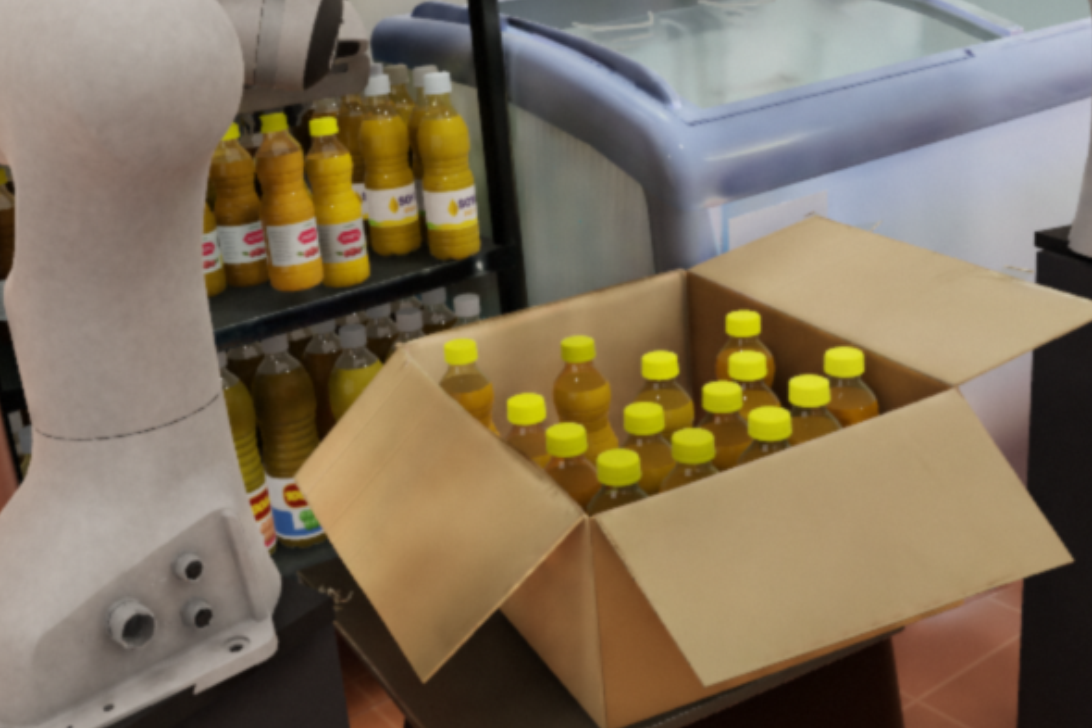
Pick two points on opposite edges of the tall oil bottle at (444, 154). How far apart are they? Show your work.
True size ≈ 19.9 cm
Edges: (438, 94), (456, 258)
Apparent size = √((456 - 438)² + (258 - 94)²) = 165 px
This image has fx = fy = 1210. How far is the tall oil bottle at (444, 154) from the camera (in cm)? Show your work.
Distance from the camera = focal length × true size / apparent size = 1210 × 19.9 / 165 = 145.9 cm
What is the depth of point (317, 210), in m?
1.42
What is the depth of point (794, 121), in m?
1.39
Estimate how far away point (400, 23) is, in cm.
172.5
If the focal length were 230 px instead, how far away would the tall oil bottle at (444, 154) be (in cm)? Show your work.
Distance from the camera = focal length × true size / apparent size = 230 × 19.9 / 165 = 27.7 cm
